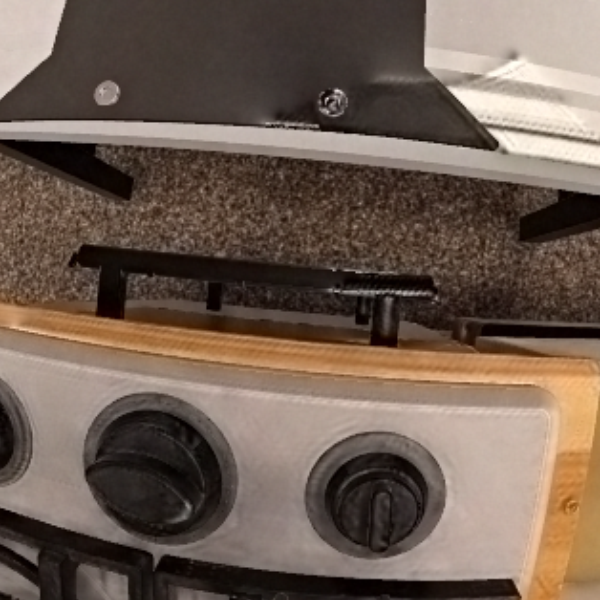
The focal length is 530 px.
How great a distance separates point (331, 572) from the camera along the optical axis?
17.9 cm

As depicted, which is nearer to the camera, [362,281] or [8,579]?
[8,579]

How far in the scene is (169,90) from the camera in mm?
150

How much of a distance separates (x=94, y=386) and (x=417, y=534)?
5.02 inches

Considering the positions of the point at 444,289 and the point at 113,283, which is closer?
the point at 113,283

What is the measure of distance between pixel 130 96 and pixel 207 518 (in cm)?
14.4

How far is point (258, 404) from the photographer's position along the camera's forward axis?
0.180m

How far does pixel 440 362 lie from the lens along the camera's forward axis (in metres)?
0.187

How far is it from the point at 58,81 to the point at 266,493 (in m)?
0.158

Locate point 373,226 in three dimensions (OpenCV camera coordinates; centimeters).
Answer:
(10.0, -10.0, 71.2)

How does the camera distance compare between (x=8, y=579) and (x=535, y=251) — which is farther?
(x=535, y=251)

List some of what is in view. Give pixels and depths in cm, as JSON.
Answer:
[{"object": "black burner knob", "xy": [134, 472], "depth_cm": 16.1}]

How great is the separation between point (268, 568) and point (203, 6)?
196 mm

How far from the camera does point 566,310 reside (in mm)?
693

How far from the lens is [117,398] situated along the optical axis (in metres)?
0.184

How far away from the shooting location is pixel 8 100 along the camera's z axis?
0.154 meters

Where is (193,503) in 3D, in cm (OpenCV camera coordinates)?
(-3.5, 6.6, 16.1)

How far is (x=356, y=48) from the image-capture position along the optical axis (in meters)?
0.145
